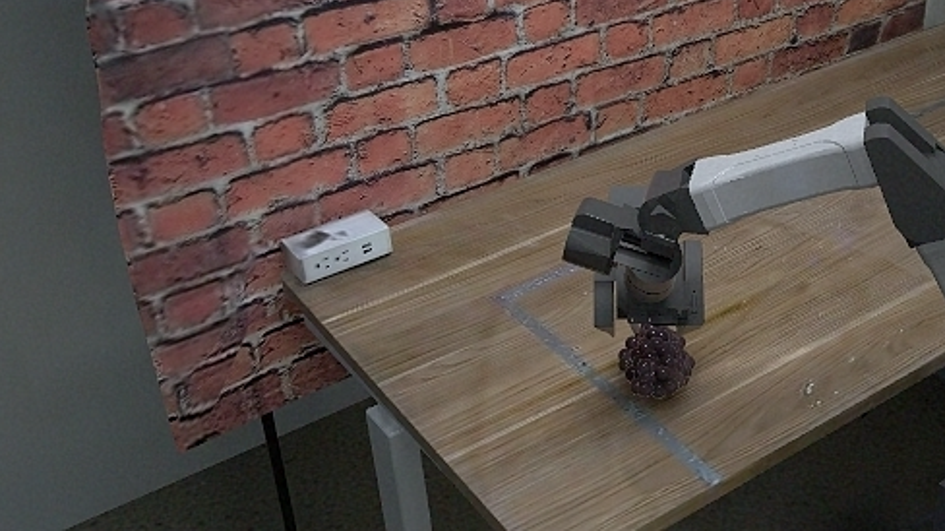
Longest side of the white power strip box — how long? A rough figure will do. 15 cm
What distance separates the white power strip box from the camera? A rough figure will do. 172 cm
